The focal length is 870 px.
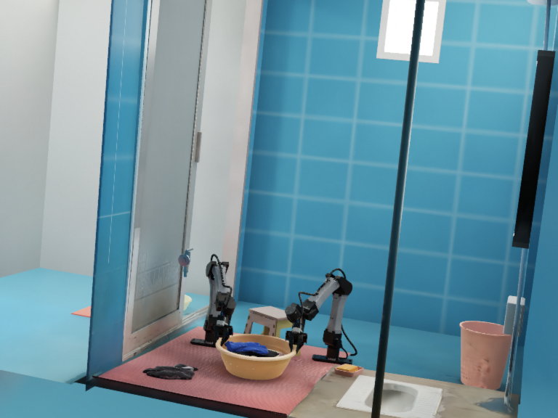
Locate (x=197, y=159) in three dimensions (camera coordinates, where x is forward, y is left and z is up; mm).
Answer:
(4545, 427, 260)

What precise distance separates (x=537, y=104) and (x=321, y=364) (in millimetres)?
1752

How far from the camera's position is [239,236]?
17.533 feet

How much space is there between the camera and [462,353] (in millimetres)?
4170

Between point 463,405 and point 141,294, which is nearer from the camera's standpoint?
point 463,405

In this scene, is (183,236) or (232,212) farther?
(232,212)

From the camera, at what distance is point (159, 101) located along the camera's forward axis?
4.05 meters

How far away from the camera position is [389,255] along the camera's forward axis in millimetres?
3269

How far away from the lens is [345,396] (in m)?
3.70

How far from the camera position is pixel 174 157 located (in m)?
4.32

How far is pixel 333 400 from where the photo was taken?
11.985ft

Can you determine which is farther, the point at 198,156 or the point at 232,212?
the point at 232,212

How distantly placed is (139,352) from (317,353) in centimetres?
92.5

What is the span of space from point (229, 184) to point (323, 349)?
128.5 centimetres

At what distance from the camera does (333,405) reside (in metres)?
3.59

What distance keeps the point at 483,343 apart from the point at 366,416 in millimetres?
874

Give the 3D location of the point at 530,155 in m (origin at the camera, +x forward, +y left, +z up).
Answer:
(3.178, -0.919, 0.195)
